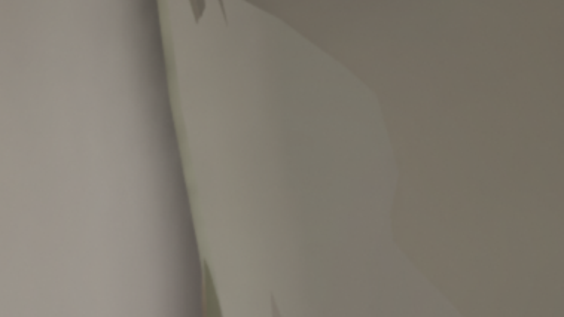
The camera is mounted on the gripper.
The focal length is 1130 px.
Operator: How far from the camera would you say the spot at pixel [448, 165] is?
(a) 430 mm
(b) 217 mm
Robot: b
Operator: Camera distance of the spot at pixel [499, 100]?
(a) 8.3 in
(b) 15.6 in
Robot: a
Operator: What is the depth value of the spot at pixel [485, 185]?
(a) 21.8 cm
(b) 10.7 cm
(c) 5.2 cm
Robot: a
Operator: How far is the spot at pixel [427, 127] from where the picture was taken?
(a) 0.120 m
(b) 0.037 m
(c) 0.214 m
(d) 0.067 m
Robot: c
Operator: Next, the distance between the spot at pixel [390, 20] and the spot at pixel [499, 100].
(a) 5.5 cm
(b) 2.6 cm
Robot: b
